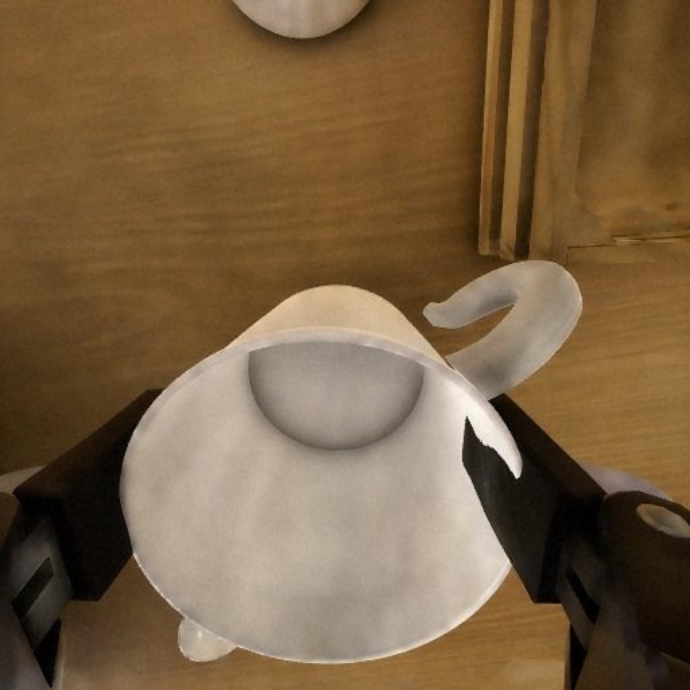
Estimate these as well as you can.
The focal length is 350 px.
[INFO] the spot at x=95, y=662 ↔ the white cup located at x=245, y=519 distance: 27.8 cm
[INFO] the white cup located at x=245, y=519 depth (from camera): 9.6 cm
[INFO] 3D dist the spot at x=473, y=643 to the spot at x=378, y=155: 31.0 cm
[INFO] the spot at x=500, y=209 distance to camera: 14.2 cm
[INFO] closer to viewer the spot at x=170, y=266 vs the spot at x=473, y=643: the spot at x=170, y=266
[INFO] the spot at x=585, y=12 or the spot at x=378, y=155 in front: the spot at x=585, y=12
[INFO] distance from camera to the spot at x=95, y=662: 24.8 cm
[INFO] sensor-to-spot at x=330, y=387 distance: 13.2 cm
